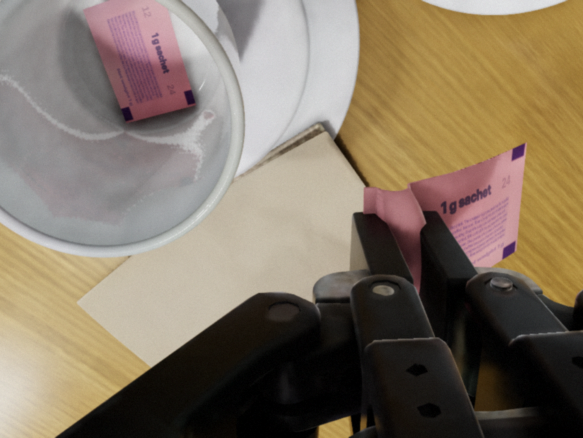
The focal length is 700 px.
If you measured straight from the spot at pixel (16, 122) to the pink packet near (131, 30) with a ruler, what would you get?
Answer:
That's roughly 8 cm.
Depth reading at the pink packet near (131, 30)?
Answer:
I'd estimate 31 cm.
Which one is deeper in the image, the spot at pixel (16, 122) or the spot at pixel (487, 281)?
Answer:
Looks like the spot at pixel (16, 122).
